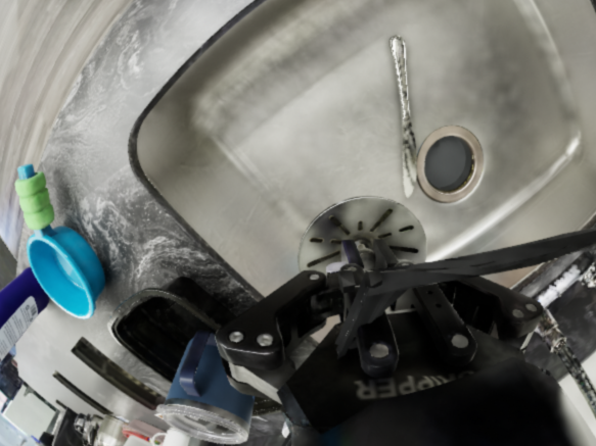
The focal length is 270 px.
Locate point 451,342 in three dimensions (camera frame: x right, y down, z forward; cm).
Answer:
(4.6, 3.6, 6.5)

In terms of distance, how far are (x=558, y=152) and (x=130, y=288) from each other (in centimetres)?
67.4

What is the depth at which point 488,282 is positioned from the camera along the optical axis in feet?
0.32

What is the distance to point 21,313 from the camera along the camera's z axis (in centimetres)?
22.2

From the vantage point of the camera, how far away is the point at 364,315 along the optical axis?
0.259 ft

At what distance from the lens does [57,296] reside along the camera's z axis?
0.777 ft

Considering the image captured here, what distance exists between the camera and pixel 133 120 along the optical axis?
0.18 metres

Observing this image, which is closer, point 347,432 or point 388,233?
point 347,432

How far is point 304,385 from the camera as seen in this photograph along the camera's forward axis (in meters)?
0.06

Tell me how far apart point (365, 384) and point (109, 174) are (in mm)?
253

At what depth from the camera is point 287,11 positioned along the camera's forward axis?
22.7 centimetres

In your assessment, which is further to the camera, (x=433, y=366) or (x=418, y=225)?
(x=418, y=225)

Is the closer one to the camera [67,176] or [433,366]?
[433,366]

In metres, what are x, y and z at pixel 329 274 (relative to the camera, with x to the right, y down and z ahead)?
(0.016, 0.025, 0.130)

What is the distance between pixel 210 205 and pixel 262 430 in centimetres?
47.7

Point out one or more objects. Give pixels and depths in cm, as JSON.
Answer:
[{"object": "gooseneck tap spout", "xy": [568, 359], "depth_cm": 16.0}, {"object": "knife", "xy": [399, 61], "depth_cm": 26.4}, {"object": "travel mug lid", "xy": [194, 428], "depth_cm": 21.4}, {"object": "blue pan", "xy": [47, 252], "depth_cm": 23.4}]

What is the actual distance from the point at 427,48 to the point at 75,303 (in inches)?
21.96

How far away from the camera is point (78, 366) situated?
41.3 centimetres
